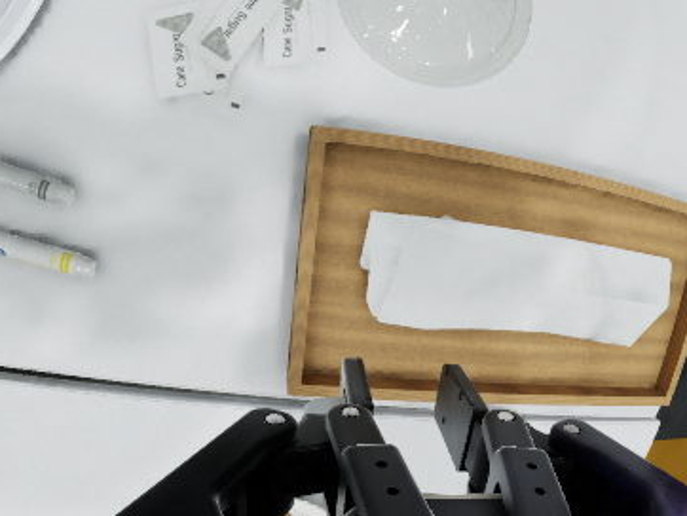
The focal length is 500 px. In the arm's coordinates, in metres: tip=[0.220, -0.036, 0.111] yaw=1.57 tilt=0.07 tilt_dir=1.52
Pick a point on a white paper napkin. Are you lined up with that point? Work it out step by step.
White paper napkin: pixel (441, 272)
Where the gripper would land: (349, 283)
Offset right in the image ≈ 0.054 m
Offset up in the image ≈ 0.013 m
Image right, in the arm's axes = (cos(yaw), sin(yaw)) = (cos(1.57), sin(1.57)) = (0.001, 1.000)
Image up, in the arm's axes = (-sin(yaw), cos(yaw)) = (-1.000, 0.001)
Move = offset right × image right + offset up × image up = 0.054 × (0.001, 1.000) + 0.013 × (-1.000, 0.001) = (-0.013, 0.054) m
Target = tip + move = (0.220, -0.036) + (-0.013, 0.054) = (0.207, 0.018) m
Distance to move = √((-0.013)² + 0.054²) = 0.056 m
Lined up (within 0.02 m)? 0.056 ≥ 0.02, so no
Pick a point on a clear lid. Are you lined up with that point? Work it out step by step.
Clear lid: pixel (443, 2)
Where the gripper would land: (349, 283)
Offset right in the image ≈ 0.035 m
Offset up in the image ≈ 0.168 m
Image right, in the arm's axes = (cos(yaw), sin(yaw)) = (cos(1.57), sin(1.57)) = (0.001, 1.000)
Image up, in the arm's axes = (-sin(yaw), cos(yaw)) = (-1.000, 0.001)
Move = offset right × image right + offset up × image up = 0.035 × (0.001, 1.000) + 0.168 × (-1.000, 0.001) = (-0.168, 0.035) m
Target = tip + move = (0.220, -0.036) + (-0.168, 0.035) = (0.052, -0.001) m
Distance to move = √((-0.168)² + 0.035²) = 0.172 m
Lined up (within 0.02 m)? 0.172 ≥ 0.02, so no
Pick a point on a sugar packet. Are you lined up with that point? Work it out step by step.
Sugar packet: pixel (236, 10)
Where the gripper would land: (349, 283)
Offset right in the image ≈ -0.076 m
Offset up in the image ≈ 0.161 m
Image right, in the arm's axes = (cos(yaw), sin(yaw)) = (cos(1.57), sin(1.57)) = (0.001, 1.000)
Image up, in the arm's axes = (-sin(yaw), cos(yaw)) = (-1.000, 0.001)
Move = offset right × image right + offset up × image up = -0.076 × (0.001, 1.000) + 0.161 × (-1.000, 0.001) = (-0.161, -0.076) m
Target = tip + move = (0.220, -0.036) + (-0.161, -0.076) = (0.059, -0.112) m
Distance to move = √((-0.161)² + (-0.076)²) = 0.178 m
Lined up (within 0.02 m)? 0.178 ≥ 0.02, so no
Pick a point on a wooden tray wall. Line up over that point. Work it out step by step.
Wooden tray wall: pixel (534, 167)
Where the gripper would land: (349, 283)
Offset right in the image ≈ 0.103 m
Offset up in the image ≈ 0.083 m
Image right, in the arm's axes = (cos(yaw), sin(yaw)) = (cos(1.57), sin(1.57)) = (0.001, 1.000)
Image up, in the arm's axes = (-sin(yaw), cos(yaw)) = (-1.000, 0.001)
Move = offset right × image right + offset up × image up = 0.103 × (0.001, 1.000) + 0.083 × (-1.000, 0.001) = (-0.083, 0.103) m
Target = tip + move = (0.220, -0.036) + (-0.083, 0.103) = (0.137, 0.067) m
Distance to move = √((-0.083)² + 0.103²) = 0.132 m
Lined up before the move (within 0.02 m)? 0.132 ≥ 0.02, so no
